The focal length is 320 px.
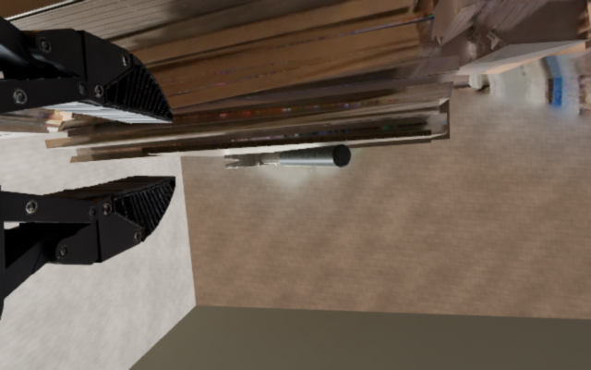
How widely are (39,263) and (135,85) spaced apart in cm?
8.3

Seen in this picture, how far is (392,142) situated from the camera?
1109 mm

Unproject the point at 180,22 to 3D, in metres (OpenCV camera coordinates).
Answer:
(-0.181, -0.255, 0.497)

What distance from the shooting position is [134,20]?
48.7 centimetres

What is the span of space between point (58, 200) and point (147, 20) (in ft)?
1.620

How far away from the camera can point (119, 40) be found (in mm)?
540

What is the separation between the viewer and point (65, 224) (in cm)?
11.0

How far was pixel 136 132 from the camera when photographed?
20.28 inches

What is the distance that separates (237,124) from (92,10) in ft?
0.838

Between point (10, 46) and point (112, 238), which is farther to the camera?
point (112, 238)

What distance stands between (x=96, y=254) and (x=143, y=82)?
0.081 m

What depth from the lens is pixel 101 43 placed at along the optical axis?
0.394ft

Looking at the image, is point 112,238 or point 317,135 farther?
point 317,135

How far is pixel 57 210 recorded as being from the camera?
0.100m

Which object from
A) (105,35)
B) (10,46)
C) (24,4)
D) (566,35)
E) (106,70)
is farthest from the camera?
(105,35)

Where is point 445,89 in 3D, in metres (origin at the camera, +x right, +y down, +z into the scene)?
(0.189, -0.121, 0.399)

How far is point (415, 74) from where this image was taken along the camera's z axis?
416 mm
